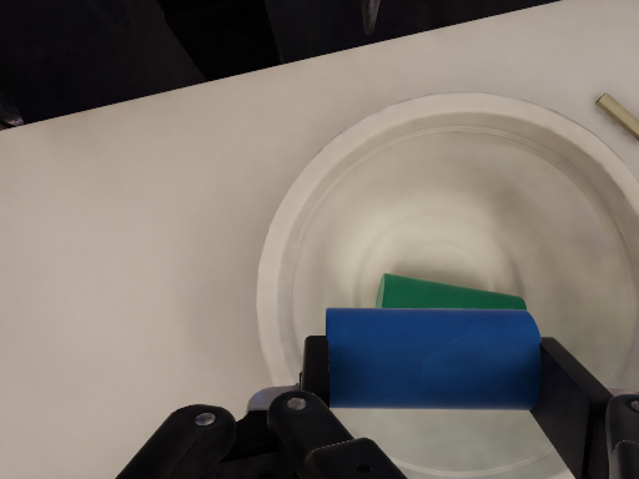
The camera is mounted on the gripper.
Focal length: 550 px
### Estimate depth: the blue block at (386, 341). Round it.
6 inches

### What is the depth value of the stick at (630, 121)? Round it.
10 inches

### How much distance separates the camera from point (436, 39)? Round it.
11 inches

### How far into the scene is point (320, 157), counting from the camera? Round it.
8 inches

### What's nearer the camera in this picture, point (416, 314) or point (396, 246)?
point (416, 314)

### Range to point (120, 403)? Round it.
10 inches

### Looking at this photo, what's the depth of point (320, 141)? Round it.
10 inches

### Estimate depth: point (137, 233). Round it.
10 inches

